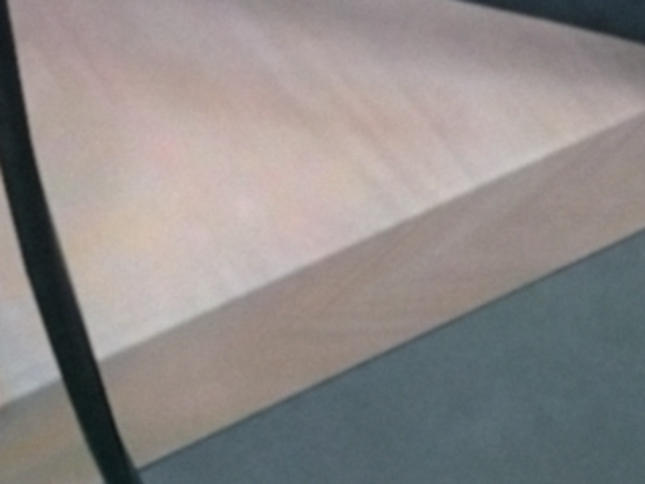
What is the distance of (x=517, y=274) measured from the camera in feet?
1.717

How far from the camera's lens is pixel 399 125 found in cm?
50.3

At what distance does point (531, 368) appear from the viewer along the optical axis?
1.495m

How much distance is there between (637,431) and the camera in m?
1.469

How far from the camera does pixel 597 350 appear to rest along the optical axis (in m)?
1.502

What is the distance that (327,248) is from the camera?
1.594 ft

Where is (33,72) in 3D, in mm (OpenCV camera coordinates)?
(-54, -32, 512)

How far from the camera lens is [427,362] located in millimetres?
1498

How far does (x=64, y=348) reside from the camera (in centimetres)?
40.8

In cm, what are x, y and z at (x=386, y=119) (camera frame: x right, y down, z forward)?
(1.2, -2.2, 50.4)

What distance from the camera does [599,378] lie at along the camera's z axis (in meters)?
1.490

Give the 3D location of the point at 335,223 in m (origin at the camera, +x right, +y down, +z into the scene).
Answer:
(0.002, -0.003, 0.489)
